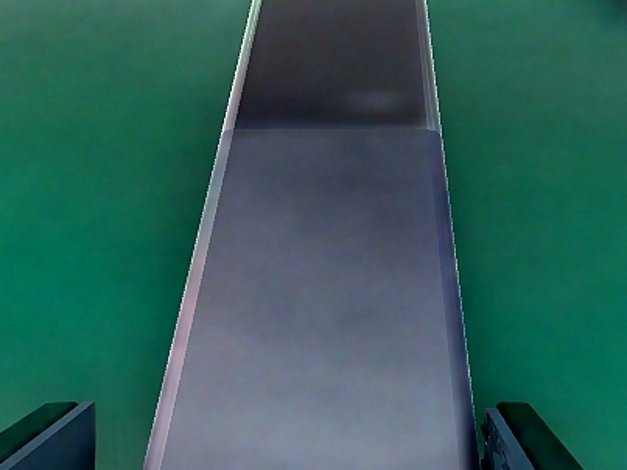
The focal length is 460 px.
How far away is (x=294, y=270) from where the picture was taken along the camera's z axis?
0.091 metres

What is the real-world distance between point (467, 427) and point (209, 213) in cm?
6.3

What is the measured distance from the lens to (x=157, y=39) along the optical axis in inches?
7.65

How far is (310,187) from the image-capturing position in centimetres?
9.9

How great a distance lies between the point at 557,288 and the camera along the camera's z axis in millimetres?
128

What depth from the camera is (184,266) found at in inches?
5.65

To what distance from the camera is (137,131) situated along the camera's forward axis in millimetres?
171

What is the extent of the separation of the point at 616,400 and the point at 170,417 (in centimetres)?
10.5

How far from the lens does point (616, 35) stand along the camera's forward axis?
0.174 m

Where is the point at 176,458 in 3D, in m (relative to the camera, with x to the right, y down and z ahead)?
(-0.020, 0.034, 0.078)

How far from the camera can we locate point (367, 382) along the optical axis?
80 mm

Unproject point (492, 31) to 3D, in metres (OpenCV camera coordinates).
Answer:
(0.077, -0.087, 0.181)

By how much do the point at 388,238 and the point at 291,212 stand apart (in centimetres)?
2.1

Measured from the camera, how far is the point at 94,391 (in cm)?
13.0

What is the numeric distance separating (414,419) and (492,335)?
5.8 cm

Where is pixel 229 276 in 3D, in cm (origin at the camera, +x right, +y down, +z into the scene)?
(-1.6, 0.7, 9.2)
